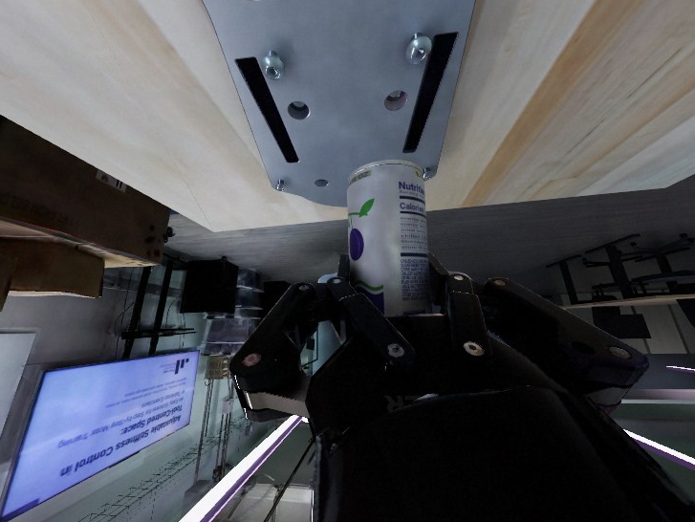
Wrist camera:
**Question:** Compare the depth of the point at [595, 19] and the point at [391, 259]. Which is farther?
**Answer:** The point at [595, 19]

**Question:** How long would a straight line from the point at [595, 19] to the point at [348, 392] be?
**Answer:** 267 millimetres

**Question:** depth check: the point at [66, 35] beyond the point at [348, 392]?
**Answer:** Yep

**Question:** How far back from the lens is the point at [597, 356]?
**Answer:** 77 millimetres

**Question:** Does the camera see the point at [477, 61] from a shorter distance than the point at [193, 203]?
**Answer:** Yep

